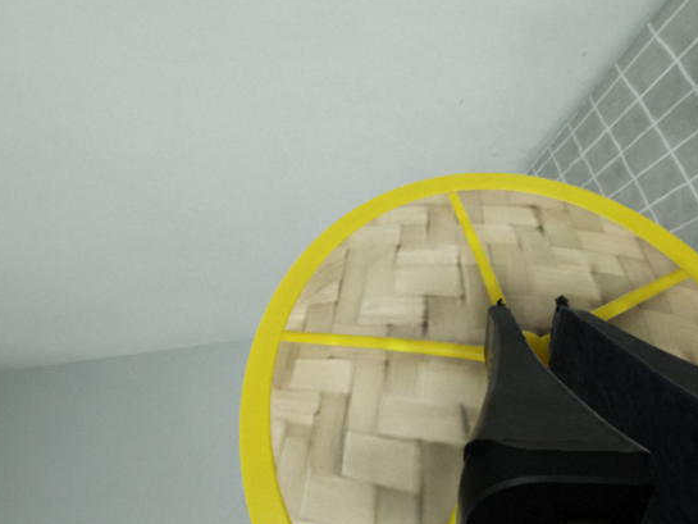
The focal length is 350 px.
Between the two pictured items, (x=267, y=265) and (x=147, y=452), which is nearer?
(x=267, y=265)

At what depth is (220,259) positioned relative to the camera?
0.775 meters

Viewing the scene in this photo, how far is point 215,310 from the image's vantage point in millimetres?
1093

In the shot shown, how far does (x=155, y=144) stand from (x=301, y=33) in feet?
0.776

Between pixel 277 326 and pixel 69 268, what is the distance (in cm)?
76.4

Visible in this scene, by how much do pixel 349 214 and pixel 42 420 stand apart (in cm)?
171.4

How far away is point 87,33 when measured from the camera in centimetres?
32.7

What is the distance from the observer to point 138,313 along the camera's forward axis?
1021mm

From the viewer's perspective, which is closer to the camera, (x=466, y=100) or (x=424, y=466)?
(x=424, y=466)

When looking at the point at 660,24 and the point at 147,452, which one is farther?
the point at 147,452

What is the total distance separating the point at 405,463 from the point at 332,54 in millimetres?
380

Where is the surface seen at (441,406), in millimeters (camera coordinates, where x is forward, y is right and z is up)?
(120, 33, -51)

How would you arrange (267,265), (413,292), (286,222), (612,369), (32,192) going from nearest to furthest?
(612,369)
(413,292)
(32,192)
(286,222)
(267,265)

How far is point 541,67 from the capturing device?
40.4 cm

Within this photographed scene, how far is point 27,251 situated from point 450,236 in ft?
2.559

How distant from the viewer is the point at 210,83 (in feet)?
1.257

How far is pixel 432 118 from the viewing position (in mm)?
462

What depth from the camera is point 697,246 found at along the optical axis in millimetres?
324

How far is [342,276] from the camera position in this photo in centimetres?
16.4

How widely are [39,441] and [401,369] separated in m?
1.740

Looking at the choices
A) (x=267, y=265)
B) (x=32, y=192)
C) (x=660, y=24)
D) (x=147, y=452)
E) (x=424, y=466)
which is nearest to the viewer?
(x=424, y=466)

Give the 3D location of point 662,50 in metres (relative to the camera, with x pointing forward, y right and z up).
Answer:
(0.341, 0.332, 0.223)

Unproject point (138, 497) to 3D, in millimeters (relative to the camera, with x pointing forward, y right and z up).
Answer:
(1270, -723, -821)
